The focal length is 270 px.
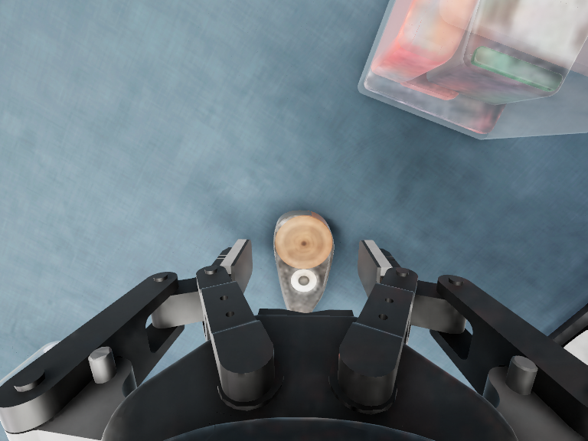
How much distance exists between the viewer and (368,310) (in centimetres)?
7.6

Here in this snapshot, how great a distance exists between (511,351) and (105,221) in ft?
0.701

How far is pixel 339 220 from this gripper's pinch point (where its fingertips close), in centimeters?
3.6

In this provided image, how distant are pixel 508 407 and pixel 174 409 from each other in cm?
7.5

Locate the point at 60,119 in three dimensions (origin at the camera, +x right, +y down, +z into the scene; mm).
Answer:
(-138, -60, 157)

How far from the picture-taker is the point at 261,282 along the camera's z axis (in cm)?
18.8

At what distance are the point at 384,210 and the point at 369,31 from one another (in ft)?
0.330

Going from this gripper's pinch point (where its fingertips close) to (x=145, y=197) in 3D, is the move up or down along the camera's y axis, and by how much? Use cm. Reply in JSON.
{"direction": "up", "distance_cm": 3.5}

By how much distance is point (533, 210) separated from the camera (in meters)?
0.169

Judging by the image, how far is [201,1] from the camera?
0.138 m

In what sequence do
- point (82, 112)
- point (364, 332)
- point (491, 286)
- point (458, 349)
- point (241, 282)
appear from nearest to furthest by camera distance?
point (364, 332), point (458, 349), point (241, 282), point (82, 112), point (491, 286)

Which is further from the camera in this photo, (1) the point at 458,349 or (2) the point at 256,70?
(2) the point at 256,70

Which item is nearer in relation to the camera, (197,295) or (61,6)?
(197,295)

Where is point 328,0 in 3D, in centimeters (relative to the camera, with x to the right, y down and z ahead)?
(1.8, -11.3, 13.7)

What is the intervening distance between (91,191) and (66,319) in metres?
0.107

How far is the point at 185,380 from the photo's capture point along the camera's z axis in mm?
62

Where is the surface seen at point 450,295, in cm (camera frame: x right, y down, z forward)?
(5.6, 2.7, 9.5)

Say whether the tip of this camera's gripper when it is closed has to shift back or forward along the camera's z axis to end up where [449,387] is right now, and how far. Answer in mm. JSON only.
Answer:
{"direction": "back", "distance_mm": 95}

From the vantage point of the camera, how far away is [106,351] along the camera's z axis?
0.069 meters

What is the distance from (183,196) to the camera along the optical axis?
0.170 m

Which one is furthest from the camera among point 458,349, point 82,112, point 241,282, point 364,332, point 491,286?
point 491,286

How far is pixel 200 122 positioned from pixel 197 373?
13.6 centimetres

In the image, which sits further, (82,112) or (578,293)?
(578,293)

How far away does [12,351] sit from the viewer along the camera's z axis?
21.0 centimetres

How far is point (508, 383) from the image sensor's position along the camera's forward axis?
0.066 meters

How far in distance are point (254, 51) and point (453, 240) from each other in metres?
0.168

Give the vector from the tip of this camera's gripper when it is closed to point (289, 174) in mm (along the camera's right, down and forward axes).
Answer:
(-9, -49, 10)
